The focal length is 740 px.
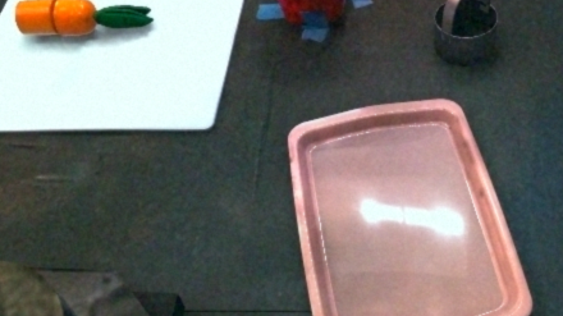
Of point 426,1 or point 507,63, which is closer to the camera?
point 507,63

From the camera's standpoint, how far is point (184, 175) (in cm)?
64.2

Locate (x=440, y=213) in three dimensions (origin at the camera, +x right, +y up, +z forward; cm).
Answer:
(12.3, -4.3, 57.5)

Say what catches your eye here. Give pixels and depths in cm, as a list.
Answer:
- metal cookie cutter [444, 22]: 65.2 cm
- pink tray [410, 259]: 55.2 cm

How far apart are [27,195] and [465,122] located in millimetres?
382

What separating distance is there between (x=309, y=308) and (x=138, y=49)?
1.132 ft

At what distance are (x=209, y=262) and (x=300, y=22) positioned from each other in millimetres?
276

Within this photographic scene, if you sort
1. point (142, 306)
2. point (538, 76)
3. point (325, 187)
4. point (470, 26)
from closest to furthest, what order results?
point (142, 306), point (325, 187), point (538, 76), point (470, 26)

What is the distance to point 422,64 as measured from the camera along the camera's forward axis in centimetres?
68.6

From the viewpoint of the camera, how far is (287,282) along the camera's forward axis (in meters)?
0.559

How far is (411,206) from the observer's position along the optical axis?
582 millimetres

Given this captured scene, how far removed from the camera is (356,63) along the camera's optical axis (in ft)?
2.296

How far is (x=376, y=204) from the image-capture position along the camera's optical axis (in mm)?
589

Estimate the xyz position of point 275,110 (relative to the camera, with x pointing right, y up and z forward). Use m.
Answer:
(-0.005, 0.043, 0.676)

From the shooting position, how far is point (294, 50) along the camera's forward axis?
28.50 inches

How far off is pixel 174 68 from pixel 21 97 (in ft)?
0.505

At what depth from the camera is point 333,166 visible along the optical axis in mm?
620

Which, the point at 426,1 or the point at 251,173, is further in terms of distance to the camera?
the point at 426,1
